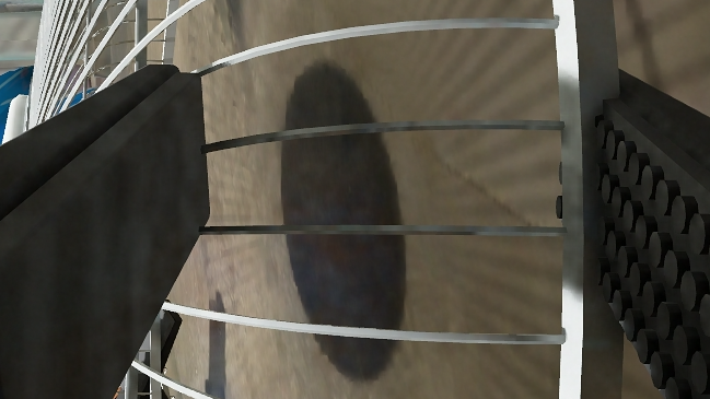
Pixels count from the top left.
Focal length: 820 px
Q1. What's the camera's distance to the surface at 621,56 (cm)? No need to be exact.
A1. Approx. 15 cm.

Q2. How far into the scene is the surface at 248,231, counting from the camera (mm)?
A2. Approx. 99 mm.

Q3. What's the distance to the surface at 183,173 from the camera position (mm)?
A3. Approx. 97 mm.

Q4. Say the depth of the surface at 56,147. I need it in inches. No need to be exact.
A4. Approx. 3 in.

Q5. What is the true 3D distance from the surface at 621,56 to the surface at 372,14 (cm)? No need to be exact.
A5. Approx. 11 cm.

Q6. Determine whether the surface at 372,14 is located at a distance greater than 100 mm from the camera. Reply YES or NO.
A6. YES.

